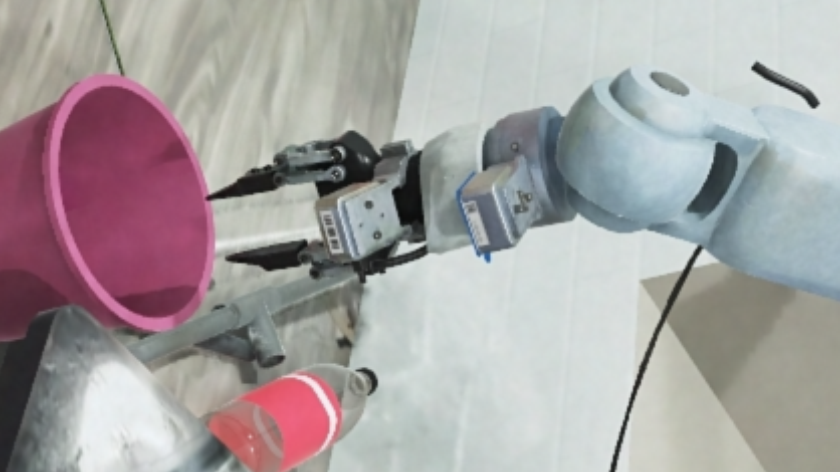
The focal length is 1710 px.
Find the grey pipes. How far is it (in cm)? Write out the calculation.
Position in the image: (220, 322)
Opposite edges: (236, 297), (262, 367)
Size in the image = √((262 - 236)² + (367 - 297)²) = 75 px
True size ≈ 7.4 cm
Depth = focal length × true size / size in the image = 1710 × 7.4 / 75 = 168.7 cm
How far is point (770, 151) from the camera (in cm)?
104.6
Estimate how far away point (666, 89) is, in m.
1.03
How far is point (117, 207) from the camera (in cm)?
133.6
